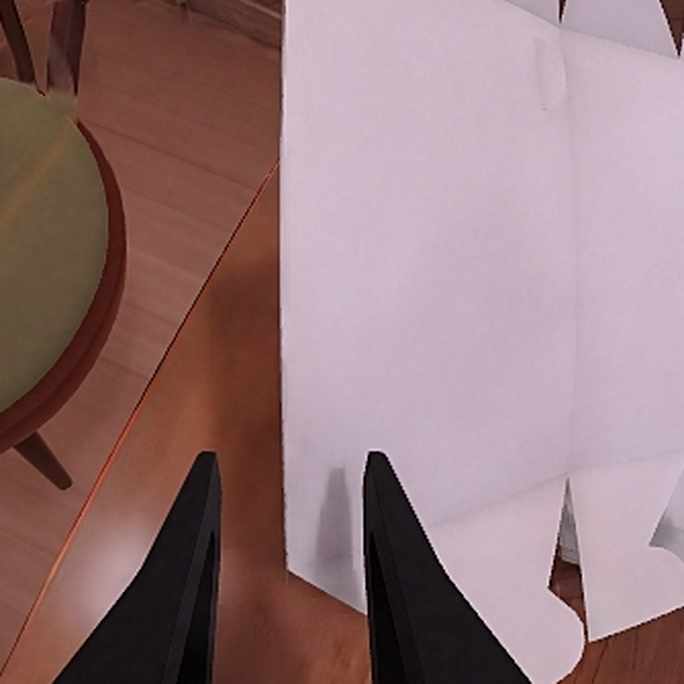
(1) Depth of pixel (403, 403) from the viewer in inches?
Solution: 6.2
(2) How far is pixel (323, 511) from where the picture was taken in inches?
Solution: 5.8
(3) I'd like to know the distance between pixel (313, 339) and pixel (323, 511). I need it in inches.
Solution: 1.7
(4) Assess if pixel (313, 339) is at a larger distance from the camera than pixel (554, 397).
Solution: No
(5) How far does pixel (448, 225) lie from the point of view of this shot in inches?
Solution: 6.4
